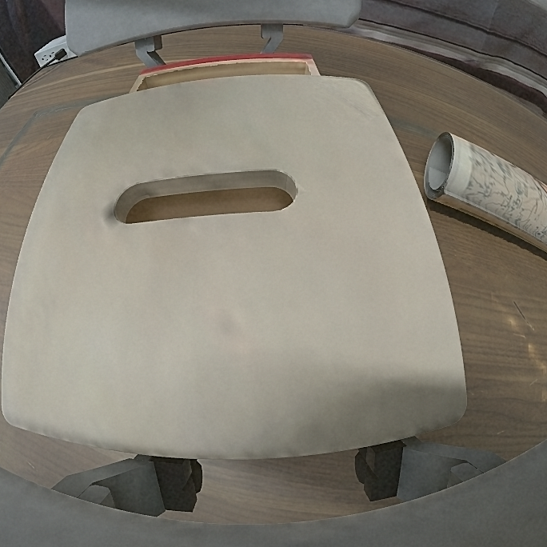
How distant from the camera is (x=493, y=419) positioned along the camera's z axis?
153mm

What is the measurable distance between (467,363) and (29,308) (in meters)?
0.256

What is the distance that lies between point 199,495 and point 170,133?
0.659ft

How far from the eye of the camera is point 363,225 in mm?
80

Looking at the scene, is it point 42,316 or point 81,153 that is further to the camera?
point 81,153

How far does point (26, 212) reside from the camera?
0.710ft

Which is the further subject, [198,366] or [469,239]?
[469,239]

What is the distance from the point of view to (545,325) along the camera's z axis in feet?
0.593

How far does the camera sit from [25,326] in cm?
6.6

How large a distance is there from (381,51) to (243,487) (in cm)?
57.5

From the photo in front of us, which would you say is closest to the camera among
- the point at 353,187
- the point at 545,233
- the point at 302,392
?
the point at 302,392

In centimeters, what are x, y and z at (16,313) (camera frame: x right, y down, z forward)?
(-8.8, 1.2, 6.8)

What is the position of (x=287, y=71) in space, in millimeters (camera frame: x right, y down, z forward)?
(9, -128, 148)

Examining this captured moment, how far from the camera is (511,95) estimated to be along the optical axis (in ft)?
1.158

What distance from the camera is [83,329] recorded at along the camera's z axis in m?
0.067

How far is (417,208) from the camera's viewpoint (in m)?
0.084

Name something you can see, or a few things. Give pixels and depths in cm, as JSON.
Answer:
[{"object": "light wooden box", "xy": [159, 352], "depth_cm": 6.6}]

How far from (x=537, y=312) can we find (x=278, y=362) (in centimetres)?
28.0
